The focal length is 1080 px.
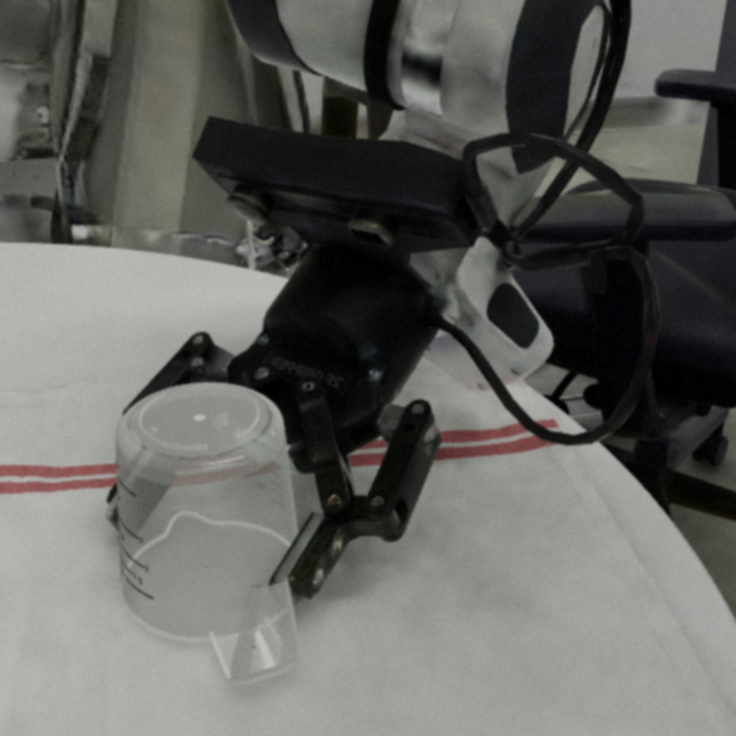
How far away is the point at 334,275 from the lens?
1.617 ft

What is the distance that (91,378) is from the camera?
25.57 inches

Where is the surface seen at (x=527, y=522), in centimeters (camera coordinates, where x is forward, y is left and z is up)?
(51.8, -7.7, -7.4)

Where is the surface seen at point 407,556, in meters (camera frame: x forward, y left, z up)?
(0.498, -0.018, -0.088)

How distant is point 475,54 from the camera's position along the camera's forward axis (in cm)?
46.3

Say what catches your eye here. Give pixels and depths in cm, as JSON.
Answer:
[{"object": "clear measuring cup", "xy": [210, 578], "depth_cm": 43.0}, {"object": "grey rounded square", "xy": [19, 20], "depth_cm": 119.5}]

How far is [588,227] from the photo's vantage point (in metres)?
1.095

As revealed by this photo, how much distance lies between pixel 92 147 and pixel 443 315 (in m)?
0.729

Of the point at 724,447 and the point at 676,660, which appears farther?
the point at 724,447

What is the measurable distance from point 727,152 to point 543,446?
45.87 inches

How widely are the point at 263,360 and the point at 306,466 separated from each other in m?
0.059

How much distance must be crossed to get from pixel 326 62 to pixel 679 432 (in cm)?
134.9

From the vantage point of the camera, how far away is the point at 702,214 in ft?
3.619

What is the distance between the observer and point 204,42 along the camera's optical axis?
1130mm

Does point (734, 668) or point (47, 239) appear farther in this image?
point (47, 239)

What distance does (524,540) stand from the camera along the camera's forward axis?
19.90 inches

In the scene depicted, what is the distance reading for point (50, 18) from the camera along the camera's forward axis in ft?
3.934

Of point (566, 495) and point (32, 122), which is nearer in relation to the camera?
point (566, 495)
